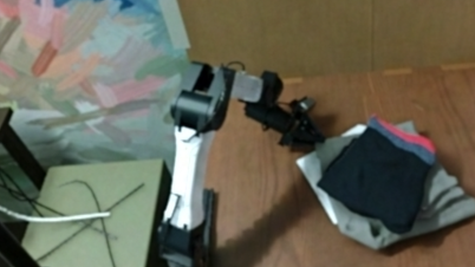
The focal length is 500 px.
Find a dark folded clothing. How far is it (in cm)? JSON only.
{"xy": [395, 174], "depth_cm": 106.2}
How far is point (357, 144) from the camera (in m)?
1.140
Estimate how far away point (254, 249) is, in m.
1.106
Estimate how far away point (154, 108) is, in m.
1.626
